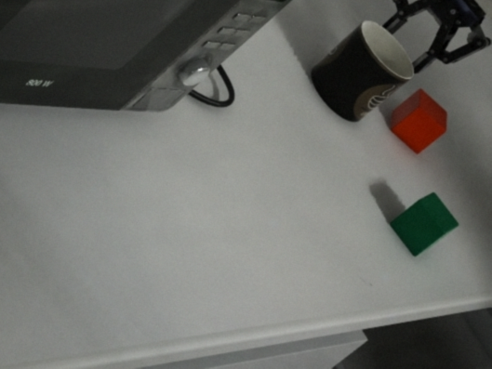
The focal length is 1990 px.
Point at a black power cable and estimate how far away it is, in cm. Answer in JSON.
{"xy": [202, 98], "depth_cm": 214.8}
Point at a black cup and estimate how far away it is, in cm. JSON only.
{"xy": [352, 69], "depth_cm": 236.1}
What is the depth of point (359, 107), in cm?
238.4
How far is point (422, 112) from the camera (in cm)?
245.5
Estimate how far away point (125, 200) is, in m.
1.915
